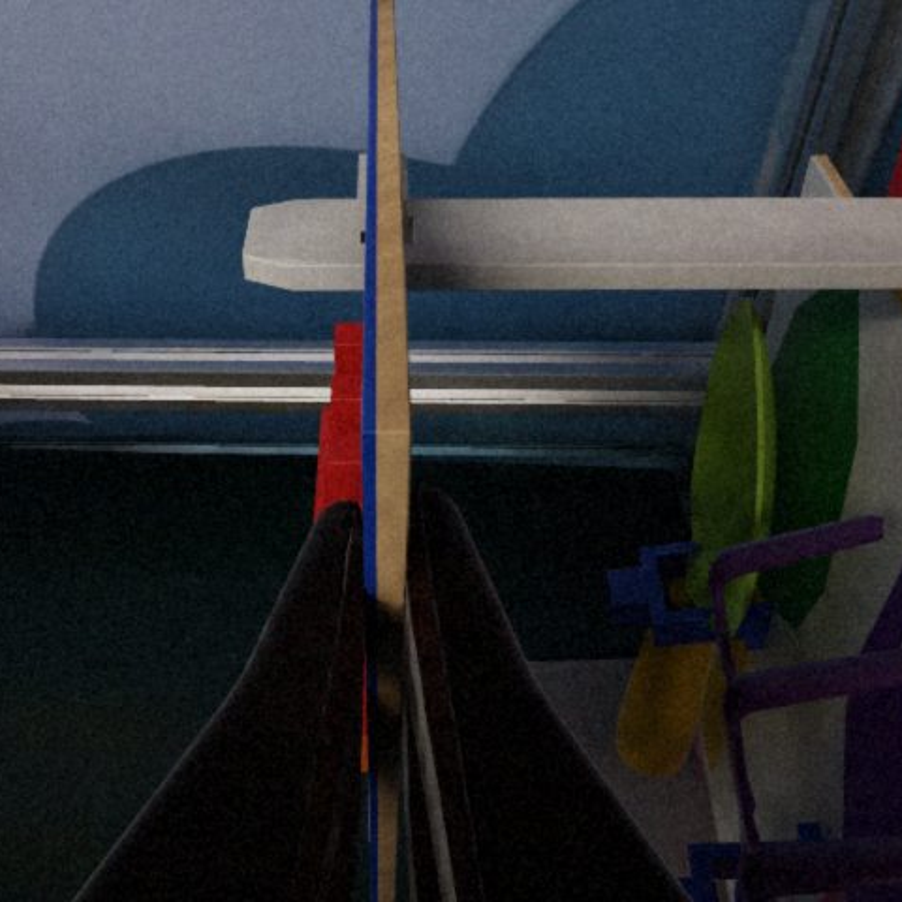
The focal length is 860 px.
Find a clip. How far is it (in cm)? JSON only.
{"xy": [668, 628], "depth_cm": 26.1}
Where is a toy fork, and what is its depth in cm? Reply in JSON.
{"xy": [852, 867], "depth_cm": 12.0}
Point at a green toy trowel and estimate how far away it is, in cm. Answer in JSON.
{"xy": [735, 465], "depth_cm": 25.3}
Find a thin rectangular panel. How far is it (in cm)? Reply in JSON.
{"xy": [382, 444], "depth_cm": 6.8}
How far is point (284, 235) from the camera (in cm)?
12.7
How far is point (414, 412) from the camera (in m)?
0.473
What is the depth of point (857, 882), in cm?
11.9
